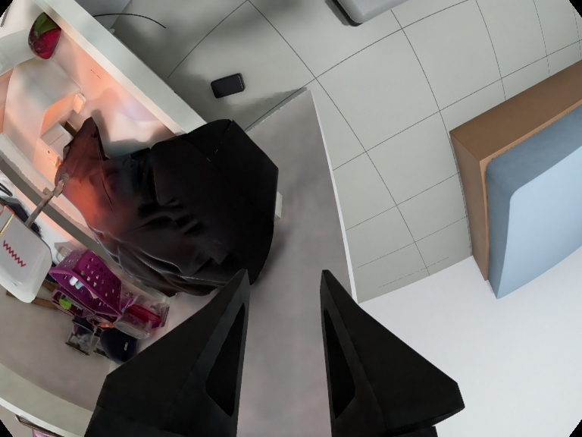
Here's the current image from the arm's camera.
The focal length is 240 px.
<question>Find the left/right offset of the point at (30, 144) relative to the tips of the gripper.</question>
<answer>Left: 41.0 cm.</answer>
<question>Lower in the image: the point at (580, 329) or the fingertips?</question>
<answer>The point at (580, 329).</answer>
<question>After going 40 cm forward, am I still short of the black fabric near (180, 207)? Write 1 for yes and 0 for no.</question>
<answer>0</answer>
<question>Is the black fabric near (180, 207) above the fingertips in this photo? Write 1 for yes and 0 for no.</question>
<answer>1.</answer>
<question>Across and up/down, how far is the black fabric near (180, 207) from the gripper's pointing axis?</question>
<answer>Left: 14.5 cm and down: 6.6 cm.</answer>
